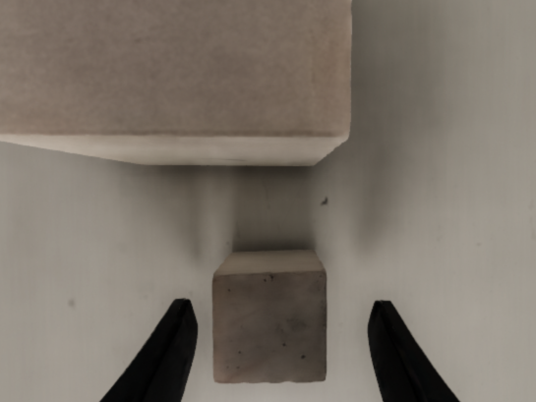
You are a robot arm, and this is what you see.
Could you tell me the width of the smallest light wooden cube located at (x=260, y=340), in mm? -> I'd estimate 40 mm.
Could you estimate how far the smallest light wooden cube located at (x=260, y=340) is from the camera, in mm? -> The depth is 105 mm.
